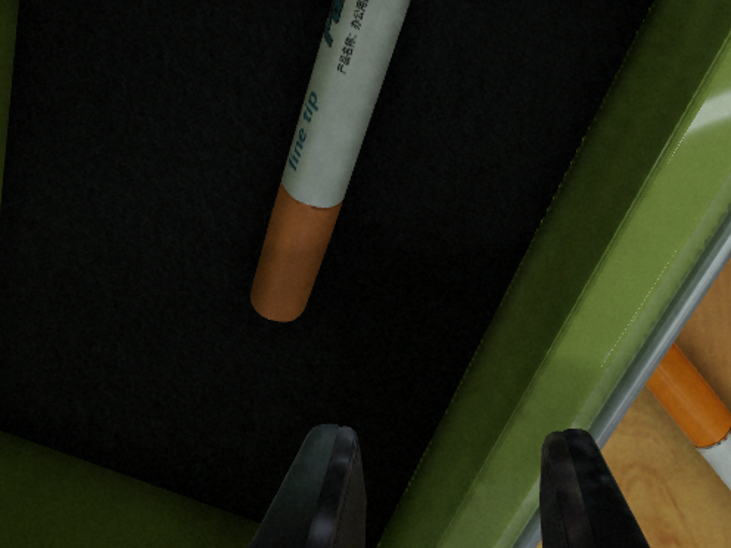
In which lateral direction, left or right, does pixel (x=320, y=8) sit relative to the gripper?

left

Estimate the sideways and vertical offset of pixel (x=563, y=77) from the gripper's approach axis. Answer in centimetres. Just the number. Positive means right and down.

1.8, -4.4

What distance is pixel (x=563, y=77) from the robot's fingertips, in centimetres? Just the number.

8.7

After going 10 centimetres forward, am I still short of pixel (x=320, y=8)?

no

